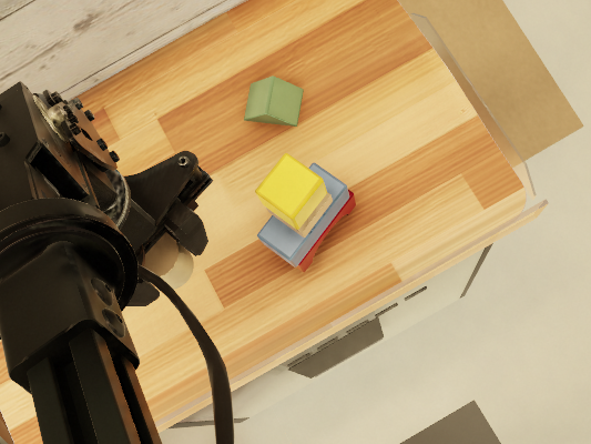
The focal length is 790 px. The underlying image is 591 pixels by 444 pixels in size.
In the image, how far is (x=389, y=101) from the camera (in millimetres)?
562

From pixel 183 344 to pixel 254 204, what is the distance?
4.29 inches

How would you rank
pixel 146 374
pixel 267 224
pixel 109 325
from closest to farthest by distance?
pixel 109 325, pixel 267 224, pixel 146 374

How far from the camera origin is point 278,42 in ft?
1.916

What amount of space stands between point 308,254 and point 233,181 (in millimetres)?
87

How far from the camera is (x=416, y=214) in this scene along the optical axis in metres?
0.541

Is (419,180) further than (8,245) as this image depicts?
Yes

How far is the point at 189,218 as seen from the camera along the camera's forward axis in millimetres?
397

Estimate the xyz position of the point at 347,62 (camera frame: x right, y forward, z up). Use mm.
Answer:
(38, 573, 116)

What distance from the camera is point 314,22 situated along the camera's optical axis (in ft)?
1.915

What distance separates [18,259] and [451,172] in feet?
1.255

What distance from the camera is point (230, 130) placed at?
57.3cm

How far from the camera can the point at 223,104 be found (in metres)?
0.579

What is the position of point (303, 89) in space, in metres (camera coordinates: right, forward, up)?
(0.006, 0.572, 0.096)

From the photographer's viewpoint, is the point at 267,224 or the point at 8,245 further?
the point at 267,224

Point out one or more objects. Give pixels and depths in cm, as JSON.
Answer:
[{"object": "yellow block", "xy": [292, 202], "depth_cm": 44.8}, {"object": "beige block", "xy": [302, 231], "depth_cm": 47.4}, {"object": "green triangle", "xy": [273, 107], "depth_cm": 55.4}, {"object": "red arch block", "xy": [342, 212], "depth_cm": 52.4}]

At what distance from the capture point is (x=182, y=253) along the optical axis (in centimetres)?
43.2

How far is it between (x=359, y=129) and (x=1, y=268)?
14.93 inches
